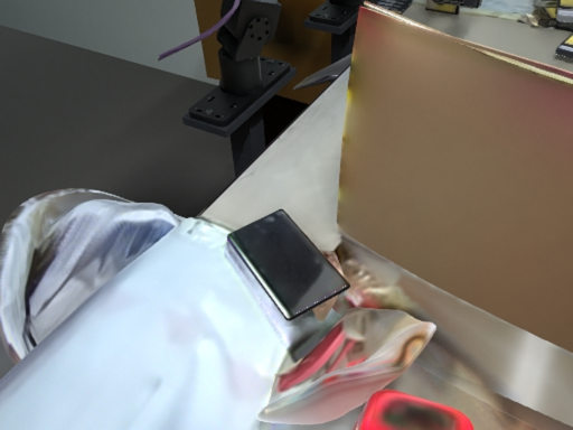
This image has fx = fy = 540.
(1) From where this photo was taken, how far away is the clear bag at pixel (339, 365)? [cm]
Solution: 47.0 cm
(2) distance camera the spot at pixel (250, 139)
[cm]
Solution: 88.5 cm
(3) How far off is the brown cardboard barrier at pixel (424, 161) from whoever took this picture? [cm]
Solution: 49.8 cm
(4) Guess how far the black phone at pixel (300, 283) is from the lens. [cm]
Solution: 55.8 cm
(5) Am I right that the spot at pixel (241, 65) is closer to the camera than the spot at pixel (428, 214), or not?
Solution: No
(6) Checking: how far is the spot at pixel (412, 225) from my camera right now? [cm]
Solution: 54.9 cm
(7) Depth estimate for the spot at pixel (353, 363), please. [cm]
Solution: 46.4 cm
